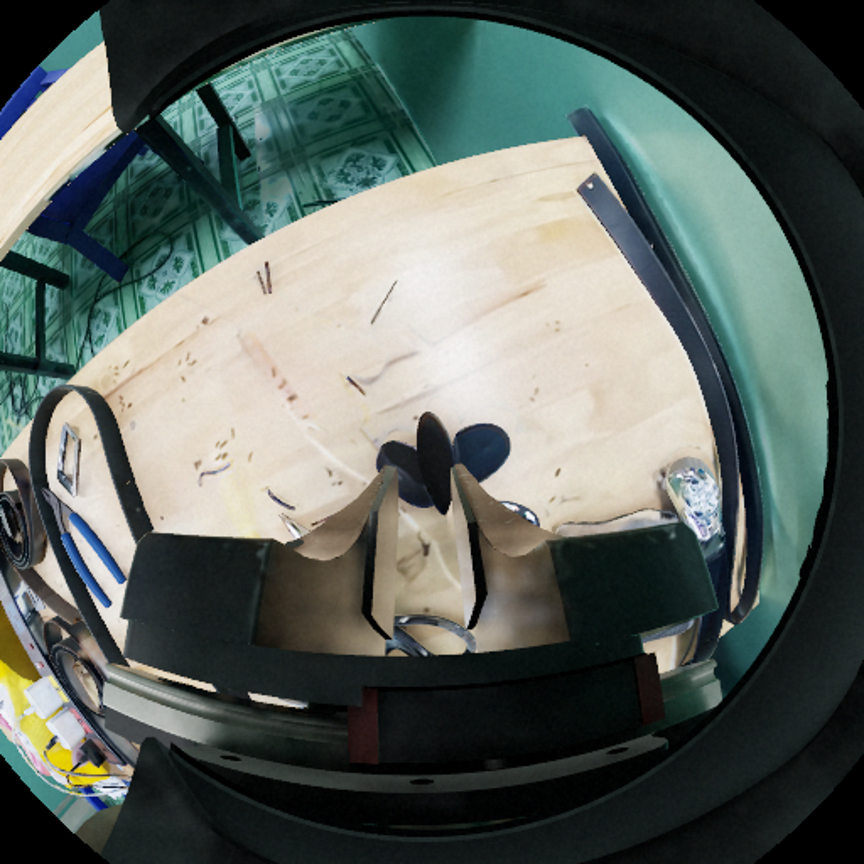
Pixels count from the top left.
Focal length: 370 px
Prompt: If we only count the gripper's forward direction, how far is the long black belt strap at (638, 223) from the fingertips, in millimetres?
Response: About 183 mm.

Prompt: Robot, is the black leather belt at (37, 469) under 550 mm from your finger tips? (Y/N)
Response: Y.

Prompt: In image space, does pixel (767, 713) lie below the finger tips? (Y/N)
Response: Y.

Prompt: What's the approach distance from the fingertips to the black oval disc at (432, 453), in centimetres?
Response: 4.5 cm more.

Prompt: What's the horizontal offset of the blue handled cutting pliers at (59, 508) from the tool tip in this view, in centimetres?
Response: I'd say 34.6 cm left.

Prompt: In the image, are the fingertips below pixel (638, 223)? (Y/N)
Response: Y.

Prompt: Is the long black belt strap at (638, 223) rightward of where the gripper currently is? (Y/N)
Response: Y.

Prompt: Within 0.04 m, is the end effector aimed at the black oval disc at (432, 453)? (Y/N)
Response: N.

